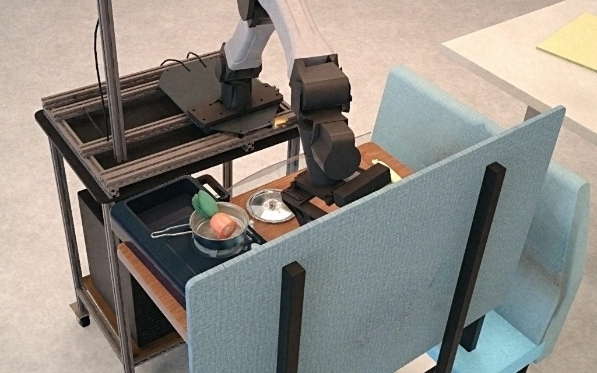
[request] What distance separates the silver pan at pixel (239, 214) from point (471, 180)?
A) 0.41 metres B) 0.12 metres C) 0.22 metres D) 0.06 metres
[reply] A)
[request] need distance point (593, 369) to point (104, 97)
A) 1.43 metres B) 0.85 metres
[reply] A)
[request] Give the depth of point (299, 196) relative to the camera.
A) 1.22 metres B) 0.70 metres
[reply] A)
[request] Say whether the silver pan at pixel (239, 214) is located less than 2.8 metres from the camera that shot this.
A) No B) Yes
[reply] B)
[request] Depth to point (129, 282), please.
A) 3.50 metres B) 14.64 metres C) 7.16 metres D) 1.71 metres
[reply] D)
